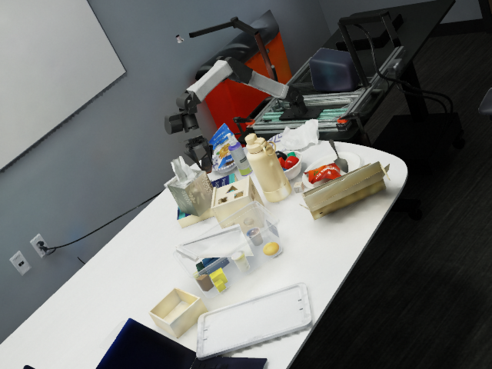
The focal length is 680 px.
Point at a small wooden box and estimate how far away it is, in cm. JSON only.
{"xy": [166, 317], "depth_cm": 213.5}
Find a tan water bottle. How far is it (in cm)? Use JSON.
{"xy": [269, 184], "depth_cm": 239.9}
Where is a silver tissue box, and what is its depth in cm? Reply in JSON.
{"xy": [187, 192], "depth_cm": 244.3}
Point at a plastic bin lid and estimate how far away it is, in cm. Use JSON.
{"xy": [275, 309], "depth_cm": 194.9}
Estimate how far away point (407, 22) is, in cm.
328.8
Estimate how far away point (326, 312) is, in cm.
303.3
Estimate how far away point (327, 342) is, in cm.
287.8
